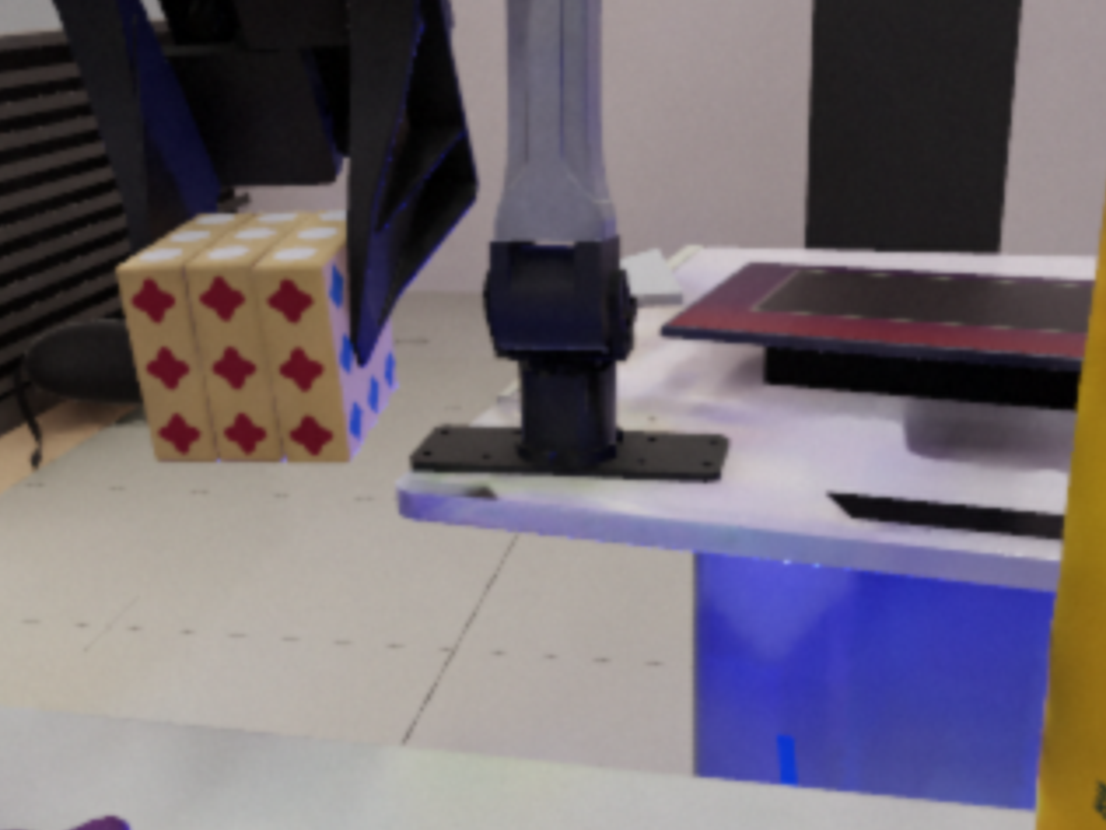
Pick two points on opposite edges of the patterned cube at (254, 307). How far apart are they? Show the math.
Physical span: about 7.5 cm
Edge pixels: (252, 213), (259, 461)
Apparent span = sqrt((259 - 252)^2 + (461 - 213)^2) = 248 px
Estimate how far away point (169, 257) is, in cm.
33.9
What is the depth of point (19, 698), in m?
2.01
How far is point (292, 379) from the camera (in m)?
0.34
